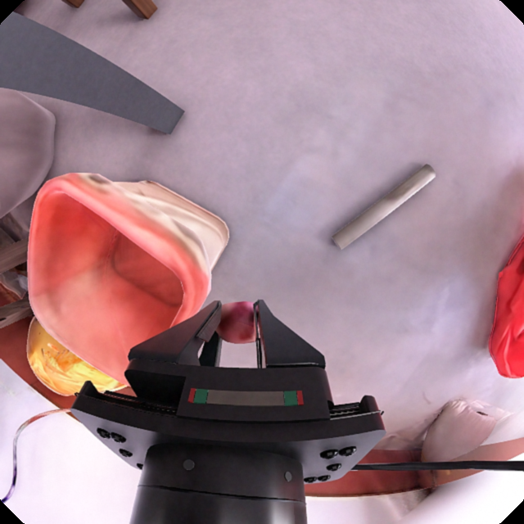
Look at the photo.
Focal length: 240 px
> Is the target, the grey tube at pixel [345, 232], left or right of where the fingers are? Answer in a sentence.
Relative to my fingers, the grey tube is on my right.
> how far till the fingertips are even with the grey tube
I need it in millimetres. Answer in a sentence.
The forward offset of the grey tube from the gripper's fingertips along the gripper's axis is 197 mm.
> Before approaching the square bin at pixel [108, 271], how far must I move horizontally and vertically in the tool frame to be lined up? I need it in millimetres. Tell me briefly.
Go 242 mm to the left and 72 mm down.
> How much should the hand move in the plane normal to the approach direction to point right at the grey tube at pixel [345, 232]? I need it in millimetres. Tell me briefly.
It's 135 mm to the right and 14 mm down.
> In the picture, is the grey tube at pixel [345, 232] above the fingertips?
Yes.
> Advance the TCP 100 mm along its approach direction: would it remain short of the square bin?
Yes
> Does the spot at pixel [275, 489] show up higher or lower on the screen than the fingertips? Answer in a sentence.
The spot at pixel [275, 489] is lower in the image.
